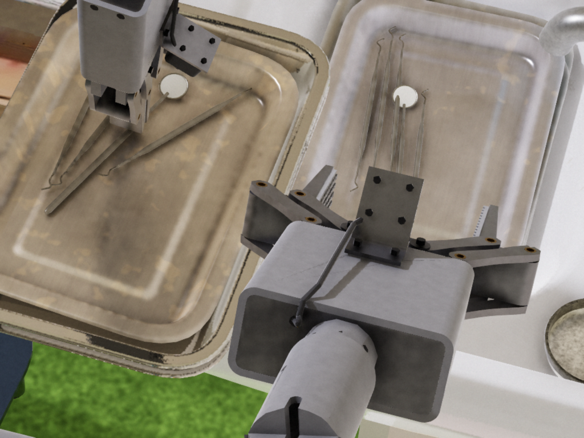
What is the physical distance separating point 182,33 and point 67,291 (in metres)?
0.186

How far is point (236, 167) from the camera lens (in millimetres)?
1389

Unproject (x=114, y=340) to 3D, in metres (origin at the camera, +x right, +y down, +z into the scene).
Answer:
(-0.112, 0.077, 1.260)

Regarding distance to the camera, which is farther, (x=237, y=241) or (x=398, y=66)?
(x=398, y=66)

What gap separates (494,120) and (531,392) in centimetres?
37.0

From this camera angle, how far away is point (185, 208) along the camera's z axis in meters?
1.361

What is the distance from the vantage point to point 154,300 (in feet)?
4.313

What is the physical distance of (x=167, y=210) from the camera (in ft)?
4.456

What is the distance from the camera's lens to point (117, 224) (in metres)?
1.345

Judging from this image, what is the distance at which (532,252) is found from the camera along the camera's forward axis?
990 mm

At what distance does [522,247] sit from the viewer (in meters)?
0.995

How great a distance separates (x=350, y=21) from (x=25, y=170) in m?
0.394

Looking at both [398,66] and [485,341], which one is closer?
[485,341]

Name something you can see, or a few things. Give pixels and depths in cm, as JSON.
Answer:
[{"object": "dental probe", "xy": [205, 116], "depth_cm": 140.5}, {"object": "grey tap", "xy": [552, 36], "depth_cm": 145.8}, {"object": "dental mirror", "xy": [409, 92], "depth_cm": 163.0}]

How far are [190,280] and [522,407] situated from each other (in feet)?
0.771

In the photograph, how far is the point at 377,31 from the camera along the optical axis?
167.4 cm

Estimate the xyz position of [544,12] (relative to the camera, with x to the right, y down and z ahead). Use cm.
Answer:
(21.6, -17.6, 170.5)

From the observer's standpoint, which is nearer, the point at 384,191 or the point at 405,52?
the point at 384,191
